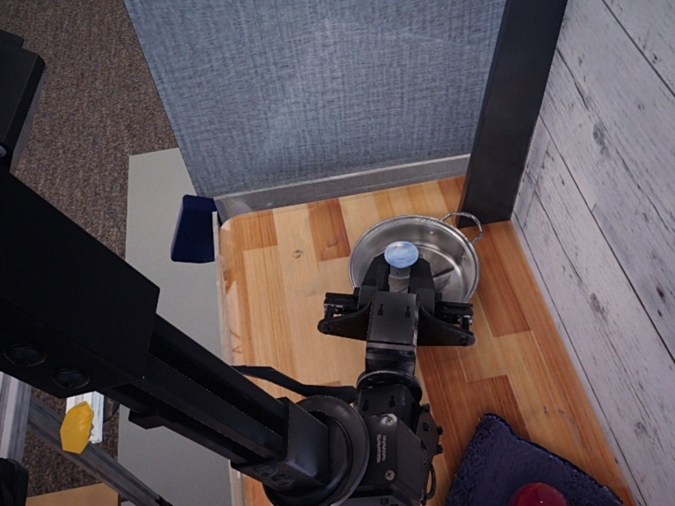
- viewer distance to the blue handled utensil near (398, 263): 40.2 centimetres.
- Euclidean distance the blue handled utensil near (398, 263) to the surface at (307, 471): 19.8 centimetres.
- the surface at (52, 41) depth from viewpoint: 162.5 centimetres.
